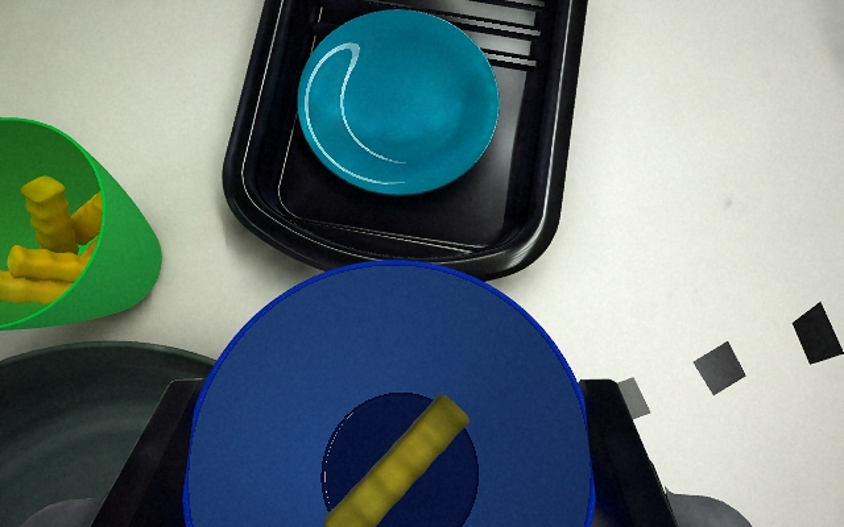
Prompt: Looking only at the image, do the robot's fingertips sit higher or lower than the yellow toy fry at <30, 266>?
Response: lower

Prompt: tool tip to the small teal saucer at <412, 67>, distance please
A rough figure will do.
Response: 8 in

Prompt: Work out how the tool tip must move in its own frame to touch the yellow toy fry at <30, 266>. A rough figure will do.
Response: left by 6 in, down by 1 in, forward by 4 in

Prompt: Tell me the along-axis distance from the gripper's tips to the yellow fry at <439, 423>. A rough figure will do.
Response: 1 in

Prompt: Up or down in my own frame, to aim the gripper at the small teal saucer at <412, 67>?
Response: up

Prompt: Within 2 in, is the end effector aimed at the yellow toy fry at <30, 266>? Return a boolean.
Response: false

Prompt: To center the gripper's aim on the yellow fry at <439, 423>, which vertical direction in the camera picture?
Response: down

